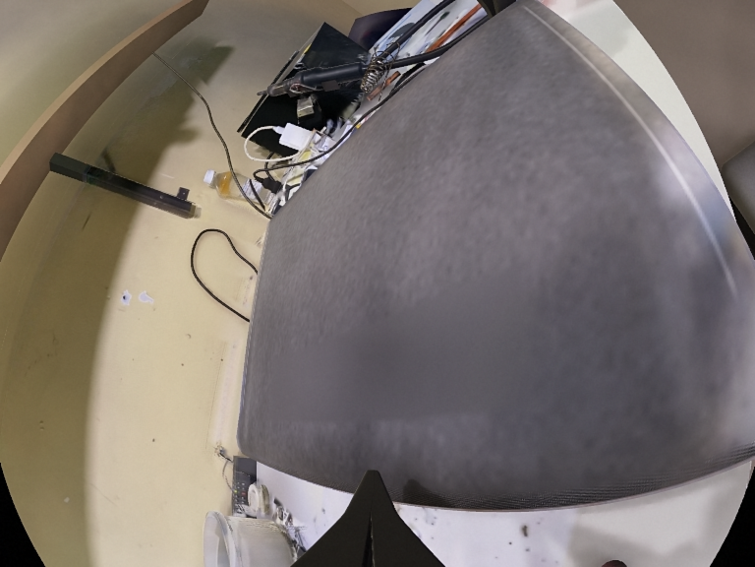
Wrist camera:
How far above or below the gripper's pointing line does the spot at (485, 302) sit in the in-hand camera, in millimetres? Just the number. Use signs: + is up.
66

I need the offset from my fingertips to the spot at (520, 244) along my own left/right, up/down and forward/back axes. Answer in millimetres. Just the number. Use signs: + is left and up and forward.
(-54, 88, 20)

Looking down the gripper's axis, how far ahead of the tips is the spot at (485, 302), in millimetres? Just the number.
21

Sideways, where's the spot at (289, 227) compared to the fingertips, in millimetres? Just the number. Use signs: + is left.
83

